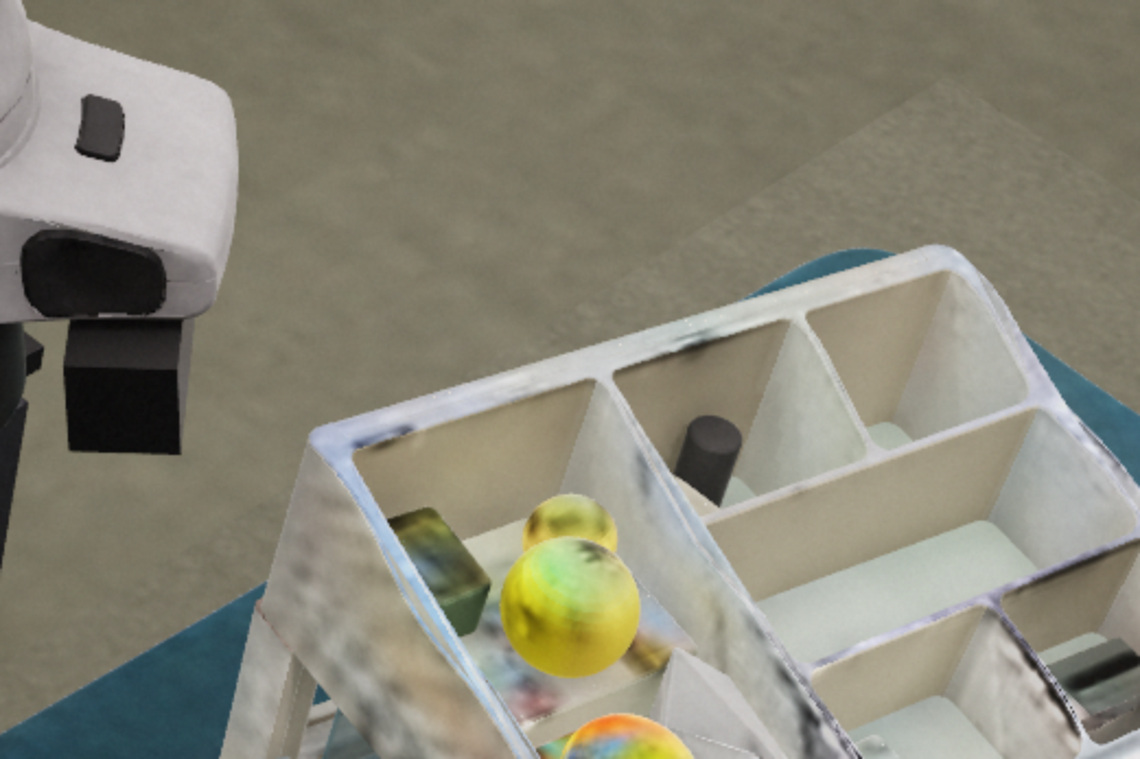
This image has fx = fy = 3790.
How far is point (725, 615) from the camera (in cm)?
94.1
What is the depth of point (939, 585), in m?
1.017
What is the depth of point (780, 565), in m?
0.987
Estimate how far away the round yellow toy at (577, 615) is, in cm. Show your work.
Physical size ≈ 3.4 cm
Edges: (519, 557), (620, 658)
Size in the image = √((620 - 519)² + (658 - 557)²) = 143 px
Distance from the camera = focal length · physical size / size in the image = 3790 · 3.4 / 143 = 90.1 cm
